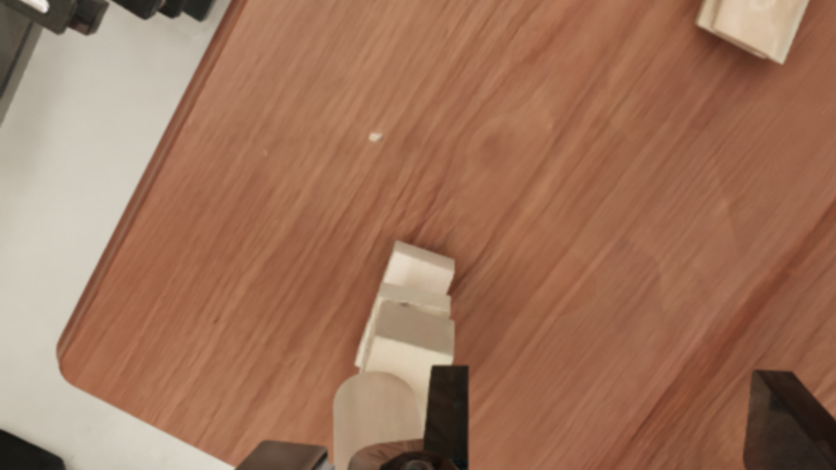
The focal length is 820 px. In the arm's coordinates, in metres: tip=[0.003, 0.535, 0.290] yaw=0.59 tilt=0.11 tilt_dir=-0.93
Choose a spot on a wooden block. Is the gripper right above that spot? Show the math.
Wooden block: at (763, 13)
Where the gripper would land: (531, 147)
Error right in the picture ~ 0.079 m
Error up in the picture ~ 0.060 m
Picture right, in the arm's axes = (cos(yaw), sin(yaw)) = (cos(0.59), sin(0.59)) = (0.831, 0.556)
Picture up, in the arm's axes = (-sin(yaw), cos(yaw)) = (-0.556, 0.831)
Move = error right * picture right + error up * picture up = 0.079 * (0.831, 0.556) + 0.060 * (-0.556, 0.831) = (0.032, 0.094) m
Target = tip + move = (0.003, 0.535) + (0.032, 0.094) = (0.035, 0.629) m
Distance to move = sqrt(0.032**2 + 0.094**2) = 0.099 m
Lined up (within 0.02 m)? 0.099 >= 0.02, so no
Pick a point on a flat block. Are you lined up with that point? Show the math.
Flat block: at (429, 301)
Where the gripper would land: (531, 147)
Error right in the picture ~ -0.041 m
Error up in the picture ~ -0.048 m
Picture right, in the arm's axes = (cos(yaw), sin(yaw)) = (cos(0.59), sin(0.59)) = (0.831, 0.556)
Picture up, in the arm's axes = (-sin(yaw), cos(yaw)) = (-0.556, 0.831)
Move = error right * picture right + error up * picture up = -0.041 * (0.831, 0.556) + (-0.048) * (-0.556, 0.831) = (-0.007, -0.063) m
Target = tip + move = (0.003, 0.535) + (-0.007, -0.063) = (-0.004, 0.472) m
Distance to move = sqrt((-0.007)**2 + (-0.063)**2) = 0.063 m
Lined up (within 0.02 m)? 0.063 >= 0.02, so no
